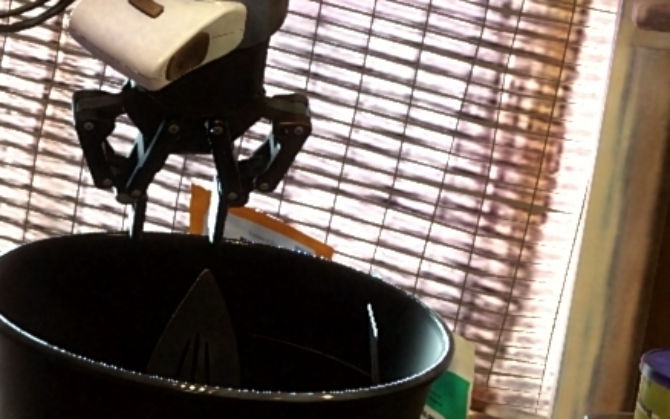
Q1. At what distance from the camera does the metal slotted server at pixel <195, 312> appear?
A1. about 1.77 m

Q2. Check: pixel <45, 349> nearer than 0.8 m to camera?
A2. no

Q3. How far apart, point to point, are pixel <661, 279> and the metal slotted server at pixel <195, 312>?
A3. about 1.18 m

Q4. Need the closer of pixel <294, 396> and pixel <559, 401> to the camera.
A4. pixel <294, 396>

Q5. How far away does pixel <225, 358> sit from the point where this was shot?
A5. about 1.78 m

Q6. Along the viewing direction, how far away is pixel <103, 271>?
A6. about 1.77 m

